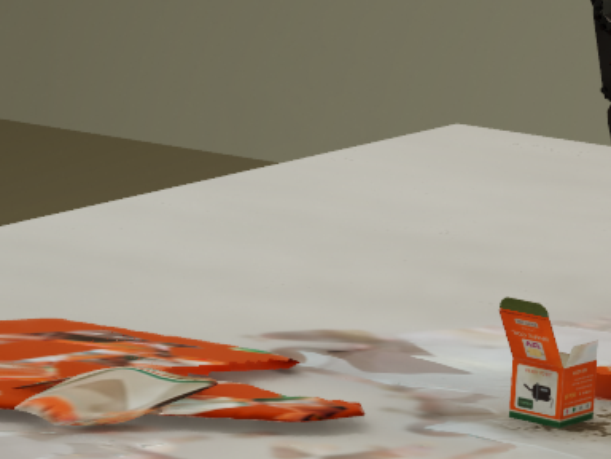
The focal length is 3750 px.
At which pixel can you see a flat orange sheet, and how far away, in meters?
(242, 400), 2.876 meters

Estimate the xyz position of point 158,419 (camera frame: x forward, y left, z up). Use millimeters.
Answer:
(2865, 112, -145)

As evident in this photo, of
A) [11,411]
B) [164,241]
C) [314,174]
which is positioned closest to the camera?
[11,411]

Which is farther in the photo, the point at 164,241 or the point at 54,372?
the point at 164,241

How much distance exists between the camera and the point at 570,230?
3.732 meters

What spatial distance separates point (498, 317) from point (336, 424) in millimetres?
451

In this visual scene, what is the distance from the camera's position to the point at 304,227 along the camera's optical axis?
3.671m

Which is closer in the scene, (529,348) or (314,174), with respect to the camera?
(529,348)

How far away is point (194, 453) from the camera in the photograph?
9.085 ft

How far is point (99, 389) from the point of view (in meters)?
2.833

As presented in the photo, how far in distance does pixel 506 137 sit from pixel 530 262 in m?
0.729

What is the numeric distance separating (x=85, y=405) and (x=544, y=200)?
3.802 feet

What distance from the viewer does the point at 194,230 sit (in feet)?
11.890

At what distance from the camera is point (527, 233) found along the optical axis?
3702mm

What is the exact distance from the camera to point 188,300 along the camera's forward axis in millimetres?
3302

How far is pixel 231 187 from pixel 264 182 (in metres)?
0.051

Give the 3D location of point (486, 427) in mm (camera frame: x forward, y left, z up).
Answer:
(2894, -139, -153)

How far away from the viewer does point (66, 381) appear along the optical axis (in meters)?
2.840
